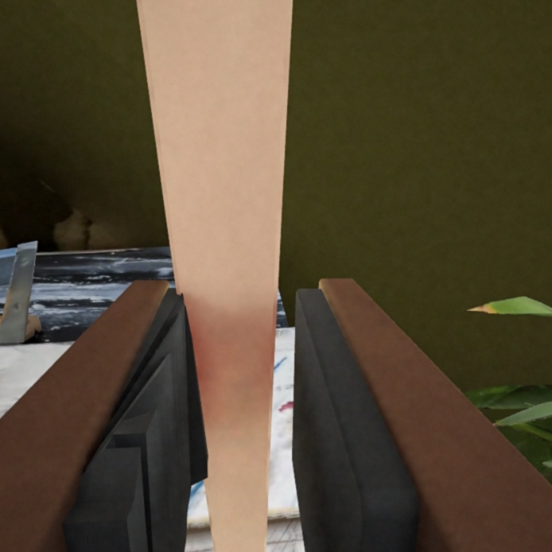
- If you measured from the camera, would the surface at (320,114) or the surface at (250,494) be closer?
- the surface at (250,494)
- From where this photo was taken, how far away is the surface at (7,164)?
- 0.527m
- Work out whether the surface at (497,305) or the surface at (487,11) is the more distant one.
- the surface at (487,11)
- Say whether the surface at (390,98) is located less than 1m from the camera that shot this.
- yes
